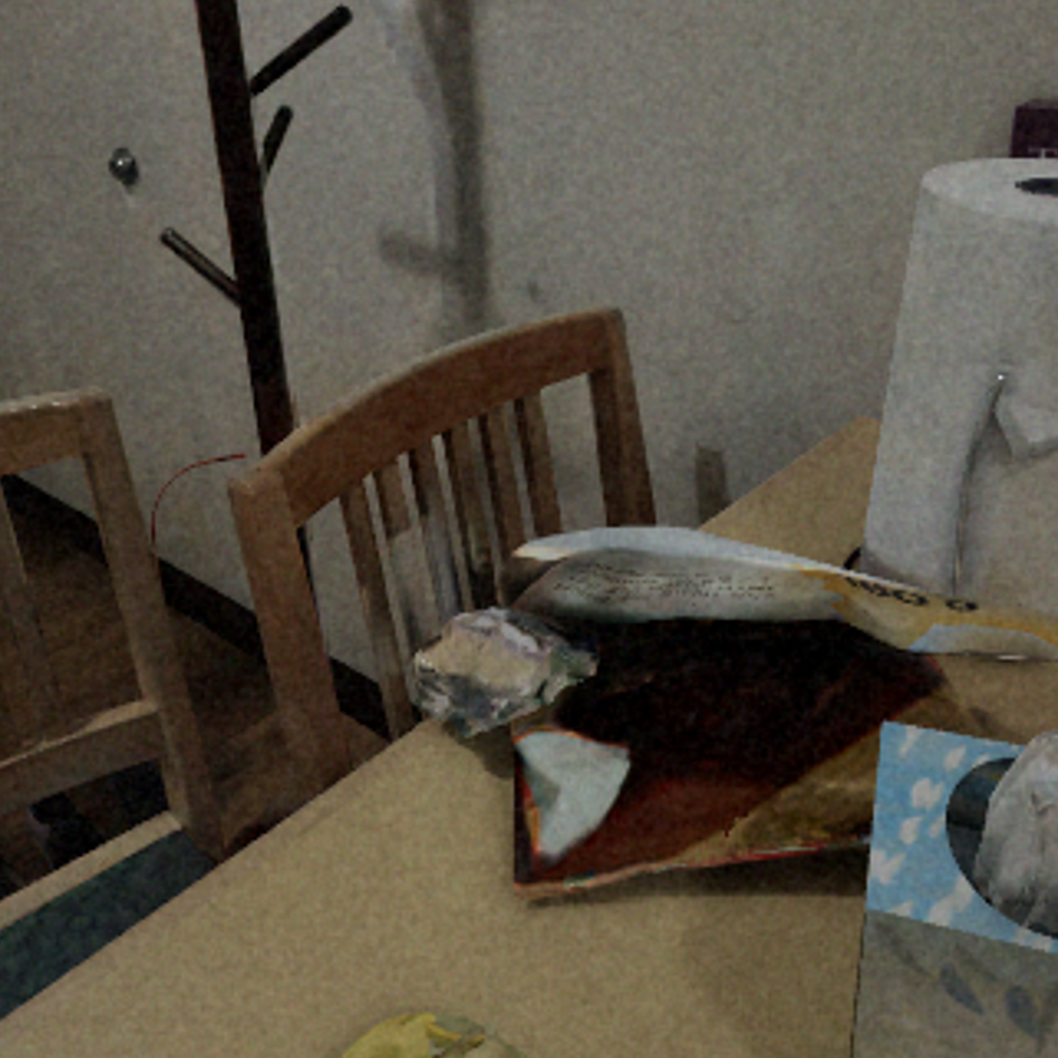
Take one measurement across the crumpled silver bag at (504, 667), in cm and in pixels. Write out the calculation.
True size ≈ 6.7 cm
Edges: (482, 610), (522, 714)
Size in the image = √((522 - 482)² + (714 - 610)²) = 111 px
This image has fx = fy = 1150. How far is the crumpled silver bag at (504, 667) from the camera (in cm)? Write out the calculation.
Depth = focal length · true size / size in the image = 1150 · 6.7 / 111 = 69.4 cm
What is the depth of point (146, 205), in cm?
189.4
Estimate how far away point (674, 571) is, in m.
0.612
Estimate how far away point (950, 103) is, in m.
0.930
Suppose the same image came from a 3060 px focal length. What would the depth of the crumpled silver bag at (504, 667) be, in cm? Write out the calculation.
Depth = focal length · true size / size in the image = 3060 · 6.7 / 111 = 184.7 cm
